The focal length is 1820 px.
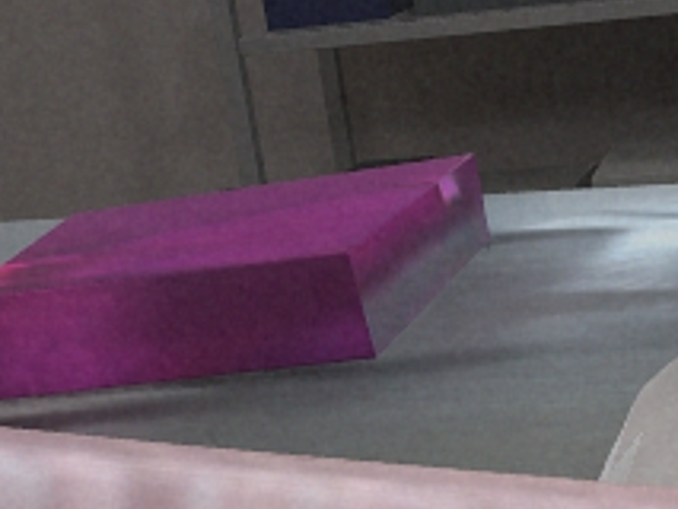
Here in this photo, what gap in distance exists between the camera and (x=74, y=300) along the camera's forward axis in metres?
0.333

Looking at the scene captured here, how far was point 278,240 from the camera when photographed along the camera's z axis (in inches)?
13.45

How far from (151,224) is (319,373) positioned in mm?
65

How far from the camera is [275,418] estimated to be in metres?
0.305

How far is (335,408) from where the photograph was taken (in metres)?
0.305

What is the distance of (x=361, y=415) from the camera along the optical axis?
299mm

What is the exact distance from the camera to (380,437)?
0.942 feet

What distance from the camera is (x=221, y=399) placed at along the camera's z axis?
1.052ft

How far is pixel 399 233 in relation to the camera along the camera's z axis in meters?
0.348

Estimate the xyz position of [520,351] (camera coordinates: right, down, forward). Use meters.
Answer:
(0.032, 0.017, 0.319)

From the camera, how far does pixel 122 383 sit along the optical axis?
0.336m

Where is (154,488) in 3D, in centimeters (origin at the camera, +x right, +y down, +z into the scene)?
(-0.8, 1.0, 8.0)

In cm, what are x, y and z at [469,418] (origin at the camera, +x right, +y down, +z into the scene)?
(2.1, 2.6, 28.9)
